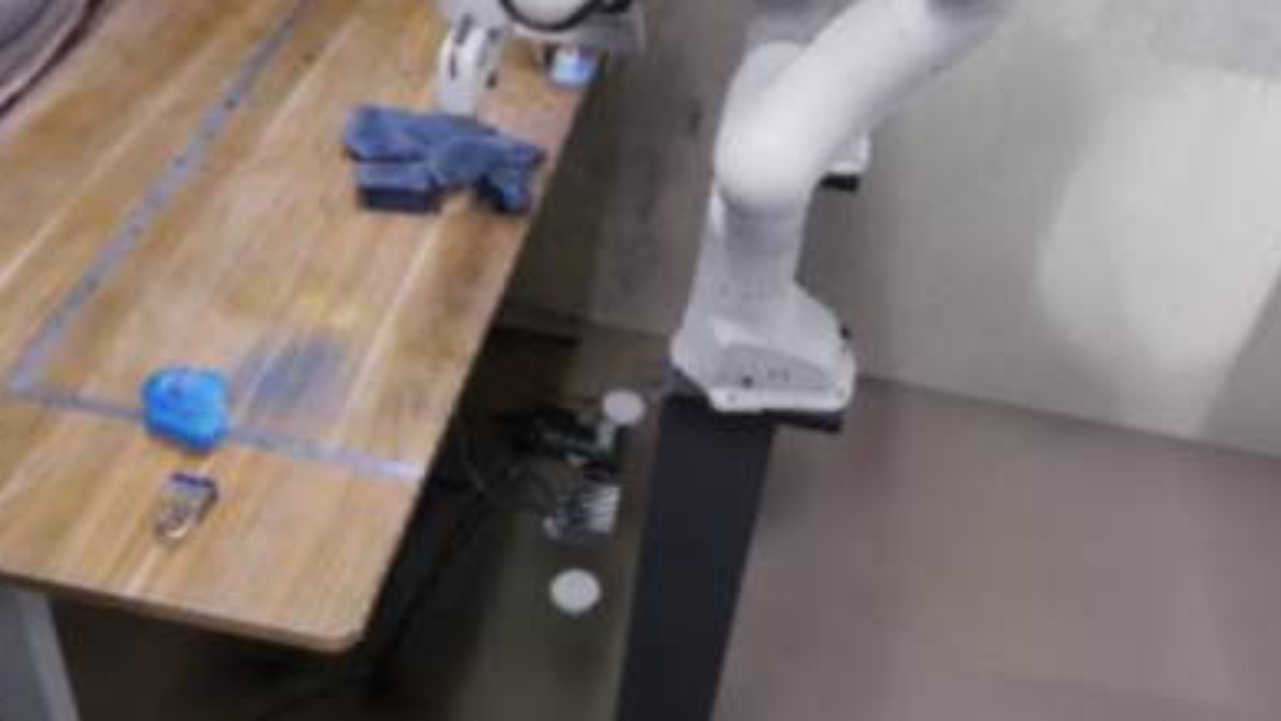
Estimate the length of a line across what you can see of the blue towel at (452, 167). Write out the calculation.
True size: about 25.4 cm
Endpoints: (349, 154), (529, 177)
Apparent size = sqrt((529 - 349)^2 + (177 - 154)^2) = 181 px
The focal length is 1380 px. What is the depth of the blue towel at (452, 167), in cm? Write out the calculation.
Depth = focal length * true size / apparent size = 1380 * 25.4 / 181 = 193.7 cm
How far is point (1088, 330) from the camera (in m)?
2.833
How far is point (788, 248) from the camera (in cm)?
152.3
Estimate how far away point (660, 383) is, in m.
2.894
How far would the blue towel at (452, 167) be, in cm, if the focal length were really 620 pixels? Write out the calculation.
Depth = focal length * true size / apparent size = 620 * 25.4 / 181 = 87.0 cm
